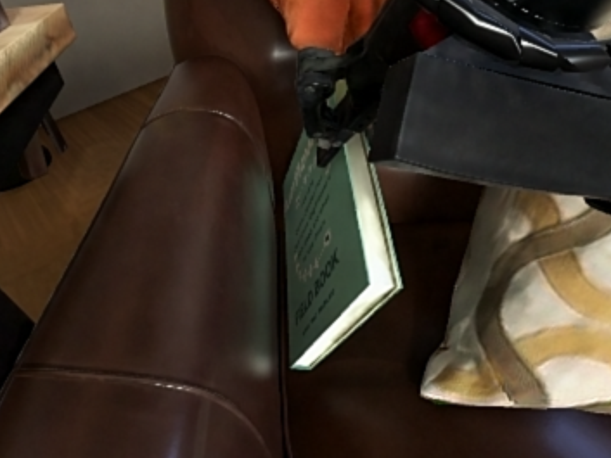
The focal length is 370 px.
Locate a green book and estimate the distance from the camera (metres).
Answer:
(322, 227), 0.312 metres

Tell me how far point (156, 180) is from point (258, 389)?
0.176 meters

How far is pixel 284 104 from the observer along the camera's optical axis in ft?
1.560

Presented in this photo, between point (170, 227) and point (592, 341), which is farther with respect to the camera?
point (592, 341)

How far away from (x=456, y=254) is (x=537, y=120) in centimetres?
32.3

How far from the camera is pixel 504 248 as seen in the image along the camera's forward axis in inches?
13.11

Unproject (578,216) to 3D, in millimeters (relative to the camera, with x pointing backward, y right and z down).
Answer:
(-300, 182, -4)

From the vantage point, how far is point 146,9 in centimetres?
181.9

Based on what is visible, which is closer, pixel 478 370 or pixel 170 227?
pixel 170 227

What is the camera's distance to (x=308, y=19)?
14.85 inches

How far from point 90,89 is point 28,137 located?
1811 millimetres

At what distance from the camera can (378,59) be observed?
0.218 metres

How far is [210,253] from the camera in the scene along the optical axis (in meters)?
0.239

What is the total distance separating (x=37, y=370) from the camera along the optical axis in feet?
0.516

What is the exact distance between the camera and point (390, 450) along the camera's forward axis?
0.996 ft

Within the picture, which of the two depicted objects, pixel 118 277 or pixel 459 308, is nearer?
pixel 118 277

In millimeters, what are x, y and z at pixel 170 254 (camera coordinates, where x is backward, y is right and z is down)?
(-225, -90, 18)

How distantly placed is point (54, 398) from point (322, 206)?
0.236 meters
